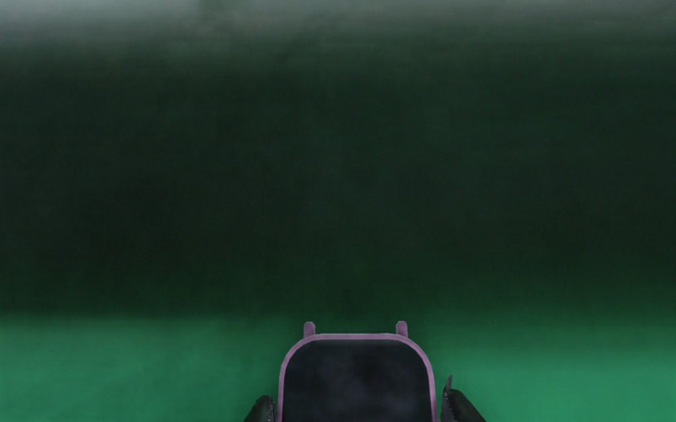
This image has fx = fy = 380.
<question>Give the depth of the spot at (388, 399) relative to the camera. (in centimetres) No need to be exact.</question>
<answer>9</answer>
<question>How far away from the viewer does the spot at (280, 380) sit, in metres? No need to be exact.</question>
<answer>0.09</answer>
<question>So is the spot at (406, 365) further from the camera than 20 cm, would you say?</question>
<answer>no</answer>
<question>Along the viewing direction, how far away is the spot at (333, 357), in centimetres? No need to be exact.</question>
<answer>9</answer>
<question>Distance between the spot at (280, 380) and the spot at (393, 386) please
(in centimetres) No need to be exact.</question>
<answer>3</answer>
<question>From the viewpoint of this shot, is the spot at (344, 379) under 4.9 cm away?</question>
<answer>no</answer>
